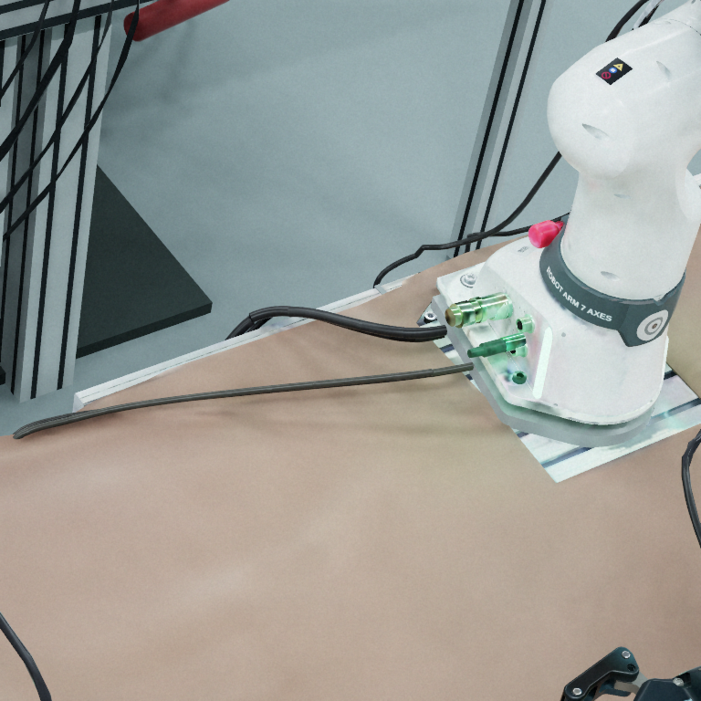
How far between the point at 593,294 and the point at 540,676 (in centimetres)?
33.7

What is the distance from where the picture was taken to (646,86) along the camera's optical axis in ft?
5.989

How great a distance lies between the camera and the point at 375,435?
6.812ft

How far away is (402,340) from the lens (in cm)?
211.8

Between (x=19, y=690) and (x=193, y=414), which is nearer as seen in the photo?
(x=19, y=690)

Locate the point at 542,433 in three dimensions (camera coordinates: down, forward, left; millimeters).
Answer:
(75, 2110, -175)

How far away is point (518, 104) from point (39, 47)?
0.785m

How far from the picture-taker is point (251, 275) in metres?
3.310

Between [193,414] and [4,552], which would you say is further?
[193,414]

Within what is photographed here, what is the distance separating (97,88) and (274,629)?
1029 millimetres

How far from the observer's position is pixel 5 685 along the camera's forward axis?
71.54 inches

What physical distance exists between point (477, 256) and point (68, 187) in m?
0.742

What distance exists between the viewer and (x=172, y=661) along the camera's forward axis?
1860 mm

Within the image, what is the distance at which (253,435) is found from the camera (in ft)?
6.732

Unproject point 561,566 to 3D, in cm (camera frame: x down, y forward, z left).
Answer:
(18.6, 200.0, -18.2)

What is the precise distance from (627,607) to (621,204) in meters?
0.345

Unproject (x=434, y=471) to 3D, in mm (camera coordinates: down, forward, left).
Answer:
(107, 2057, -75)

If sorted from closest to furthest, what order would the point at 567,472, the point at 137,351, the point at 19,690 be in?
the point at 19,690, the point at 567,472, the point at 137,351

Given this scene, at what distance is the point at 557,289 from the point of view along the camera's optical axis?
203.9 centimetres

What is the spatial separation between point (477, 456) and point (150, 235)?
1.318 metres

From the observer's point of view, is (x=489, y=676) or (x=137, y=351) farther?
(x=137, y=351)

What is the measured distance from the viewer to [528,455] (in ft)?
6.854

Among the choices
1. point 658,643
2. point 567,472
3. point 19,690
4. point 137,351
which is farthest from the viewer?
point 137,351
